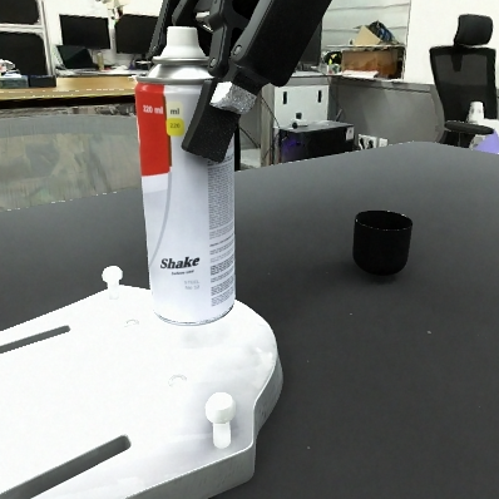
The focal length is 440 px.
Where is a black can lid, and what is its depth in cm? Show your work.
Position in the image: (372, 247)
Edge pixels: (353, 241), (409, 244)
Span in the image = sqrt((409 - 353)^2 + (244 - 241)^2) = 56 px
Physical span ≈ 4.9 cm
Distance = focal length * physical span / span in the image = 440 * 4.9 / 56 = 38.5 cm
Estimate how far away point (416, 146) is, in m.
1.02
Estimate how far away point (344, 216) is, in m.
0.57
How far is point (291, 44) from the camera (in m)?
0.20
